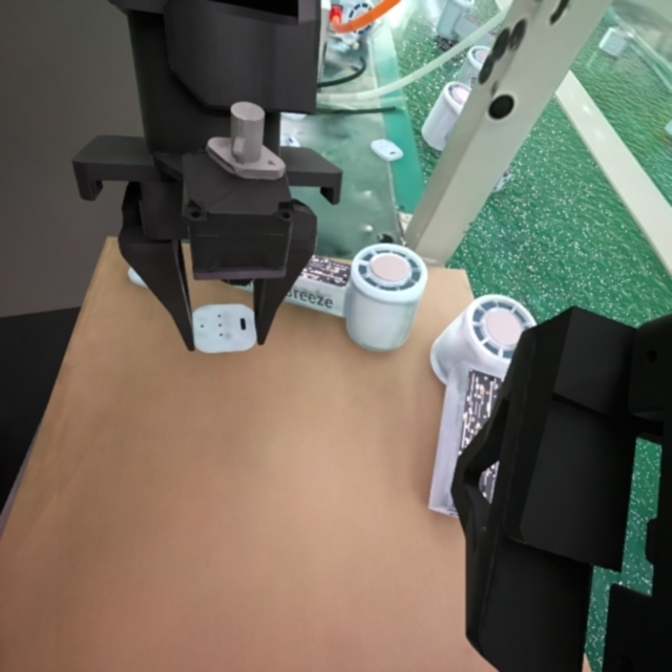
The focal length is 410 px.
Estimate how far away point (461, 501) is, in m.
0.129
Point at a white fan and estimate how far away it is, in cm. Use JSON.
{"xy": [372, 313], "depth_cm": 27.7}
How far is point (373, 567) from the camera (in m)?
0.232
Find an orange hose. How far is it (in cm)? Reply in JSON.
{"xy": [349, 26], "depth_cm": 36.4}
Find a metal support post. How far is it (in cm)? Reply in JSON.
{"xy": [516, 82], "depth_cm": 25.6}
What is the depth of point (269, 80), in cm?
14.6
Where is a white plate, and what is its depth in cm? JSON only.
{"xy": [382, 146], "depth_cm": 48.9}
